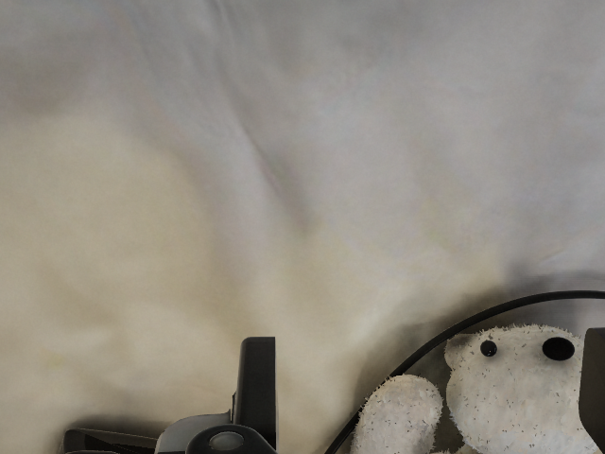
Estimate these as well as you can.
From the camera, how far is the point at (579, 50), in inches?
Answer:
12.5 inches or so.
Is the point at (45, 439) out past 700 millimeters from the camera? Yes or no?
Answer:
no
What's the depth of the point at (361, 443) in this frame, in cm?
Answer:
Around 32.4 centimeters.
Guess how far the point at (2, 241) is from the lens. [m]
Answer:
It's 0.283 meters away.
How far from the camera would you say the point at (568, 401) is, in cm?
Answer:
The point at (568, 401) sits about 29.7 centimeters away.
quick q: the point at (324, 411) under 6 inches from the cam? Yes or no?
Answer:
no
